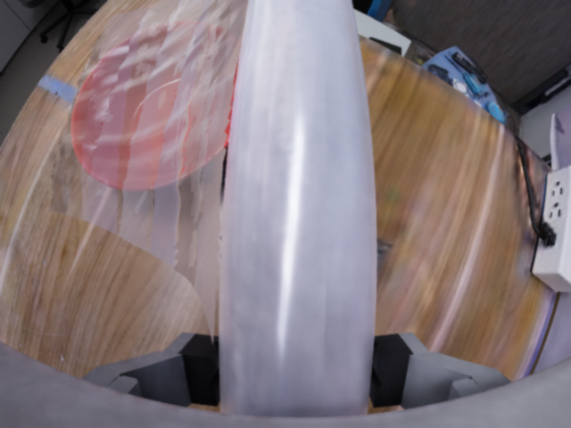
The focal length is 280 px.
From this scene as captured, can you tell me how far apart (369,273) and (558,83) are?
188.7 centimetres

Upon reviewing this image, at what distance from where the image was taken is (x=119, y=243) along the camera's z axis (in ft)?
0.728

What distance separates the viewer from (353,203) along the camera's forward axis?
6.4 centimetres

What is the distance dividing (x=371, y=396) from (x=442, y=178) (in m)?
0.236

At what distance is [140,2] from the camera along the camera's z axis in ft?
0.887

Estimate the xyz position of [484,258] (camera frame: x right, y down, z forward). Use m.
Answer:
(0.202, 0.045, 0.235)

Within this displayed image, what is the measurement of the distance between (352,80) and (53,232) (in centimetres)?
30.0

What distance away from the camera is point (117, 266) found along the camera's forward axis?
0.219m

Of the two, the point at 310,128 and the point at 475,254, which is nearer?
the point at 310,128

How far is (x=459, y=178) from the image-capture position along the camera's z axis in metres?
0.247

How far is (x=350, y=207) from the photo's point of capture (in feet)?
0.209

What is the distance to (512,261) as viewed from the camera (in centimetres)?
23.6

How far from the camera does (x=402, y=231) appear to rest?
0.773ft

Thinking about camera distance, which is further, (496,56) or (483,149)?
(496,56)

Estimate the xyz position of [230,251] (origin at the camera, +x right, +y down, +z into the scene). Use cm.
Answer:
(-1.3, 0.9, 6.7)

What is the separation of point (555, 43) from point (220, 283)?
1762 mm

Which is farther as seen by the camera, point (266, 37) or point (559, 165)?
point (559, 165)
